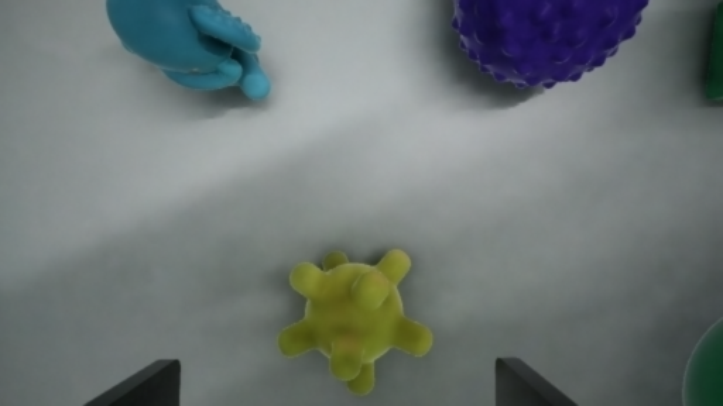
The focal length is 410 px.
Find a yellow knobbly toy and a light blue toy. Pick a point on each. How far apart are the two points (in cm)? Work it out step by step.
Yellow knobbly toy: at (359, 336), depth ≈ 18.3 cm
Light blue toy: at (192, 30), depth ≈ 15.0 cm
Difference across the image ≈ 13.8 cm
Depth difference = 18.3 - 15.0 = 3.3 cm
Straight-line distance = √(difference across the image² + depth difference²) = √(13.8² + 3.3²) = 14.2 cm
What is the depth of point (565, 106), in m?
0.23
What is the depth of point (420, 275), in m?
0.24
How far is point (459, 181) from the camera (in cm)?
23.5
